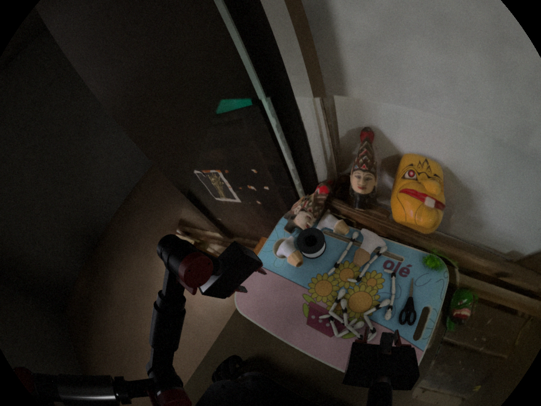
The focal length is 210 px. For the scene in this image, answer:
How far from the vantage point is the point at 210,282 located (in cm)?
43.0

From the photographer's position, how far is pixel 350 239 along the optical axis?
0.61 meters

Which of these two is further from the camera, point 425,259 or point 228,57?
point 425,259

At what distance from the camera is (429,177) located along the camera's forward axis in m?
0.44

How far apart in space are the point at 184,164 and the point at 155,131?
18.4 cm

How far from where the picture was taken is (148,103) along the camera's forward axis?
1.753ft

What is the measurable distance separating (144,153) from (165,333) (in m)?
0.73

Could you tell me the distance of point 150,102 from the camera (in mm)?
530

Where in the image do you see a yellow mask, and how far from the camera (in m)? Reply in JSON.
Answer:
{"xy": [412, 191], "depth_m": 0.461}

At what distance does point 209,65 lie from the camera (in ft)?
1.35

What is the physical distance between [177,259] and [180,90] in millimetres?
453

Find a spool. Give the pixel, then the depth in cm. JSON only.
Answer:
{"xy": [310, 249], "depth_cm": 59.9}

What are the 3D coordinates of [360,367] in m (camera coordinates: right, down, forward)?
(0.158, 0.291, 0.271)

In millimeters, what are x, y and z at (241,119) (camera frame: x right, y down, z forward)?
(-80, -229, 544)

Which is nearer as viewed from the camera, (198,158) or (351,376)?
(351,376)

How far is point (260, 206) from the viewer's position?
36.63 inches

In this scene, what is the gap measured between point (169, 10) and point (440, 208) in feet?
2.65

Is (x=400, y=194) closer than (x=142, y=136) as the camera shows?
Yes

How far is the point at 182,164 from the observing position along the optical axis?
2.556ft
